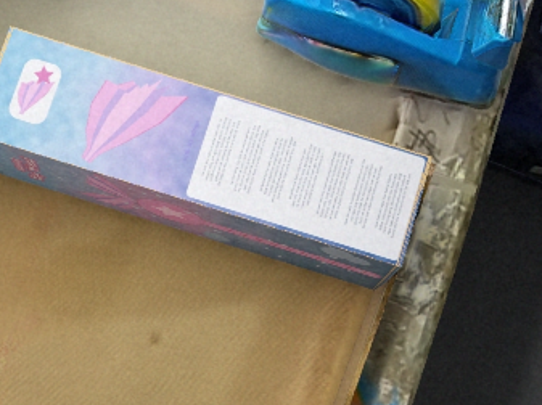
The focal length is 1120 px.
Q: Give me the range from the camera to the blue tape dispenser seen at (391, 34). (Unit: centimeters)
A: 86.5
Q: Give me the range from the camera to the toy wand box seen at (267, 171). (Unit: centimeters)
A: 80.4
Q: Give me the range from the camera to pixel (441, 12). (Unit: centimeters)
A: 87.1
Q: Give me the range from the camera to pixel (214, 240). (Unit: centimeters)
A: 88.9
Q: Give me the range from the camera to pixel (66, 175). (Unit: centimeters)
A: 83.1
